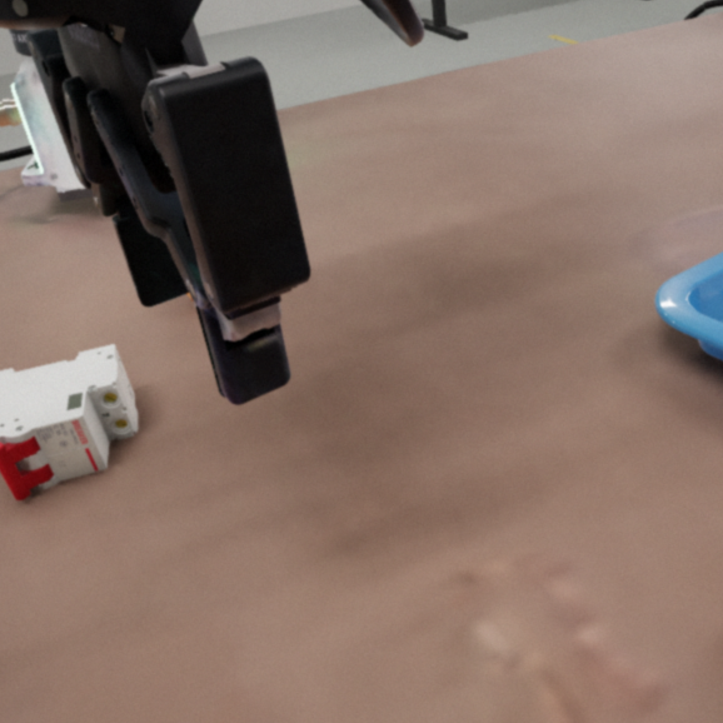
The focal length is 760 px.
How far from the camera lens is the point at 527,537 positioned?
31.3cm

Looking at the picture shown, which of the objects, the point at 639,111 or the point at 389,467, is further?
the point at 639,111

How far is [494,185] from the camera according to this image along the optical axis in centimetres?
63.9

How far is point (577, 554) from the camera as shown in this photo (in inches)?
11.87

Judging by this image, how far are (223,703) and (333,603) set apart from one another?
2.18 inches

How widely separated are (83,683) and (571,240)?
0.41 metres

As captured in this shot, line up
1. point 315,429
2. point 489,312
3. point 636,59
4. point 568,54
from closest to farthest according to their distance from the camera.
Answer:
point 315,429
point 489,312
point 636,59
point 568,54

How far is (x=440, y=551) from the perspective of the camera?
0.31 metres

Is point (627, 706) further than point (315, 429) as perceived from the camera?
No

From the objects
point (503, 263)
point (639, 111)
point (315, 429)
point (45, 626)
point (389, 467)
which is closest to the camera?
point (45, 626)

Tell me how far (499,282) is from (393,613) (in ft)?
0.88

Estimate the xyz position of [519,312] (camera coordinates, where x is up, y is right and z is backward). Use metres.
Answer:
(0.030, 0.097, -0.465)

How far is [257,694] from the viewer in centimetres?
27.0

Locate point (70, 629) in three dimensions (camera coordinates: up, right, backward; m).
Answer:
(-0.109, -0.118, -0.308)

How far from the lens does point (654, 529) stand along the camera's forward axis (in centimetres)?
30.6

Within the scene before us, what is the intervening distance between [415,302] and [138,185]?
0.959ft

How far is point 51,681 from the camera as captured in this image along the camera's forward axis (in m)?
0.29

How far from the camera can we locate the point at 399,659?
0.27m

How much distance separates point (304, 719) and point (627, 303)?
31.1cm

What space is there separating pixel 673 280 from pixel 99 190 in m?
0.29

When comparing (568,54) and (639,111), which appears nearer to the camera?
(639,111)

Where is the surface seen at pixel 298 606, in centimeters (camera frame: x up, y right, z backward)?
(-9.8, -2.5, -30.1)

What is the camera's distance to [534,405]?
1.266 feet
